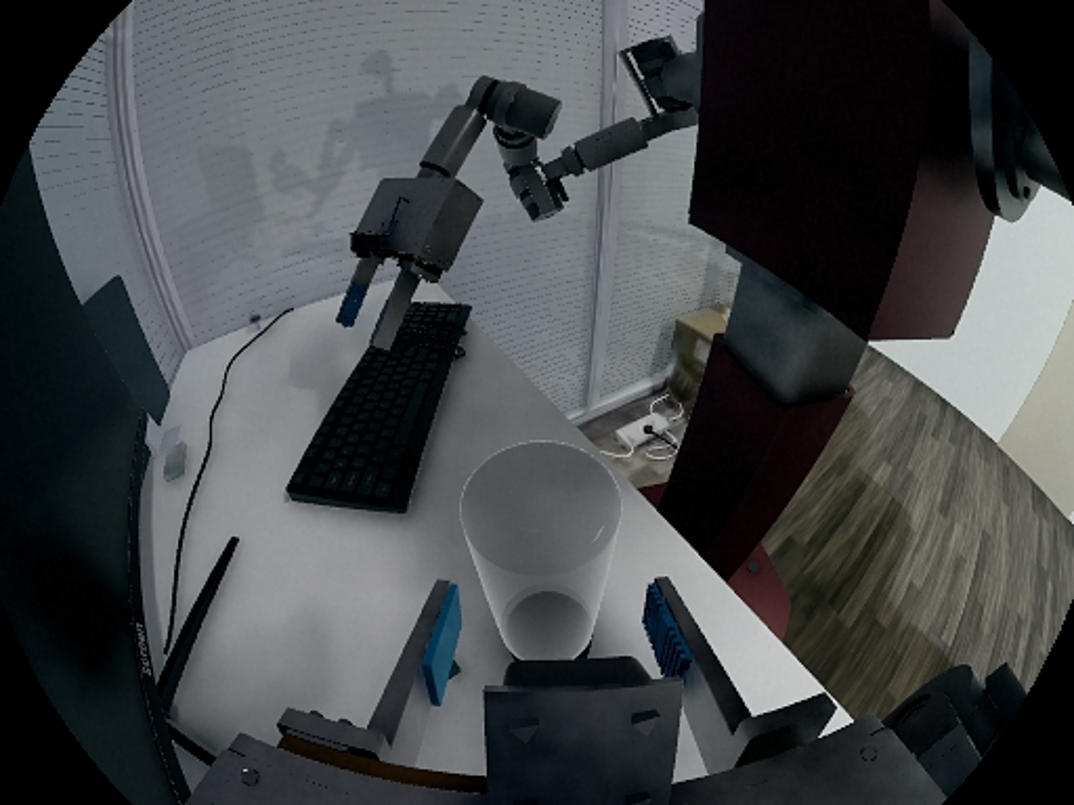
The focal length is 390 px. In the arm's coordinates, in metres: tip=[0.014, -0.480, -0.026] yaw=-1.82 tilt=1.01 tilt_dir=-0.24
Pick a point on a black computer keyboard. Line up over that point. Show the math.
Black computer keyboard: pixel (363, 453)
Where the gripper would land: (552, 612)
Error right in the picture ~ -0.193 m
Error up in the picture ~ 0.209 m
Picture right, in the arm's axes = (cos(yaw), sin(yaw)) = (cos(-1.82), sin(-1.82)) = (-0.247, -0.969)
Picture up, in the arm's axes = (-sin(yaw), cos(yaw)) = (0.969, -0.247)
Move = error right * picture right + error up * picture up = -0.193 * (-0.247, -0.969) + 0.209 * (0.969, -0.247) = (0.250, 0.135) m
Goal = tip + move = (0.014, -0.480) + (0.250, 0.135) = (0.264, -0.345) m
Distance to move = sqrt(0.250**2 + 0.135**2) = 0.284 m
Lined up before the move (within 0.02 m)? 0.284 >= 0.02, so no
